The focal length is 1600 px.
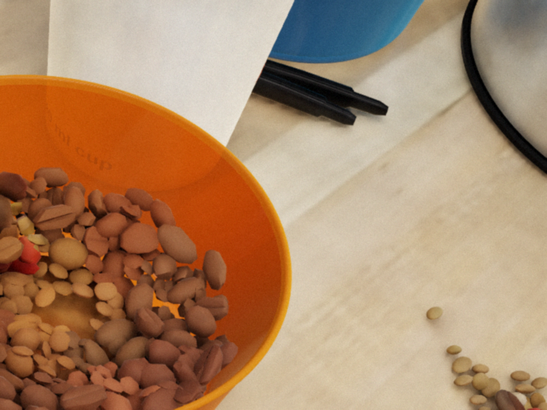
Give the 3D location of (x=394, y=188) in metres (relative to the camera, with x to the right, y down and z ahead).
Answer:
(0.039, -0.005, 0.515)

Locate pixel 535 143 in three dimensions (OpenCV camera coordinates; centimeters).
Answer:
(8.8, -2.1, 53.8)

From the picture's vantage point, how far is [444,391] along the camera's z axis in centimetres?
46.1

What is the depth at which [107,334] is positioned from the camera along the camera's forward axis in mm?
419

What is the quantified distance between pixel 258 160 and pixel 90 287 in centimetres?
8.3

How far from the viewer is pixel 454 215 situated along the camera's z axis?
1.684ft

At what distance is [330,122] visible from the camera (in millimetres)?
530

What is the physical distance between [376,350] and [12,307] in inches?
4.29

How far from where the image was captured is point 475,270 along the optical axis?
1.635 ft

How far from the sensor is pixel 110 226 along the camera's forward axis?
1.446ft

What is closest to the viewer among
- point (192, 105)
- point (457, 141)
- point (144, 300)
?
point (144, 300)

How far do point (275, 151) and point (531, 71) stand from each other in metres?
0.091

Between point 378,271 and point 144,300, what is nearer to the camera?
point 144,300

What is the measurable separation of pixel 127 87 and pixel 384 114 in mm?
112

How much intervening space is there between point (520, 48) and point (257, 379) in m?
0.159

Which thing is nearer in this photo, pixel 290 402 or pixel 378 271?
pixel 290 402

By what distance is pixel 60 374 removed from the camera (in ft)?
1.332

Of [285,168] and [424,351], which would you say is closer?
[424,351]

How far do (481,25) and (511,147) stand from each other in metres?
0.048

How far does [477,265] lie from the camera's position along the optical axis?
0.500 m

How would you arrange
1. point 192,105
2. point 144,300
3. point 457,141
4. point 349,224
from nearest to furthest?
point 144,300 → point 192,105 → point 349,224 → point 457,141

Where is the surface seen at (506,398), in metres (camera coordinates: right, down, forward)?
(0.066, 0.055, 0.454)

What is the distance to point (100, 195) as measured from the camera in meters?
0.448
